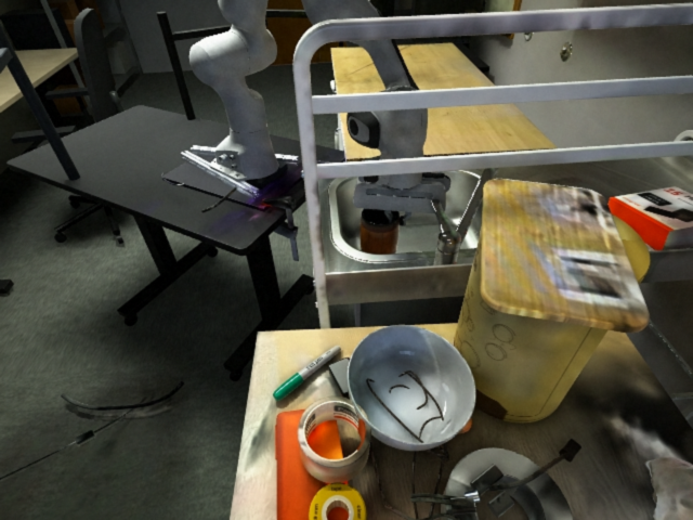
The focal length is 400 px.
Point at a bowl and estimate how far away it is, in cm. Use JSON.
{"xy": [402, 354], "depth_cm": 64.9}
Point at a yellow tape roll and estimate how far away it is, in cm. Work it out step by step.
Position in the image: (349, 499)
Opposite edges: (311, 501), (363, 501)
Size in the image = 363 - 311 = 52 px
Real size: about 6.1 cm
Distance = focal length * real size / size in the image = 400 * 6.1 / 52 = 46.9 cm
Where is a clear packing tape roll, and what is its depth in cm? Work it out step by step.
Position in the image: (321, 465)
Opposite edges: (298, 439), (370, 439)
Size in the image = 370 - 298 = 72 px
Real size: about 9.0 cm
Distance = focal length * real size / size in the image = 400 * 9.0 / 72 = 50.0 cm
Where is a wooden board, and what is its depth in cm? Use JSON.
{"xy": [537, 270], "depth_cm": 41.6}
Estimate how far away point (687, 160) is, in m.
1.18
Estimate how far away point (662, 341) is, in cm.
134.2
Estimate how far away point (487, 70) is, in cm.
238.1
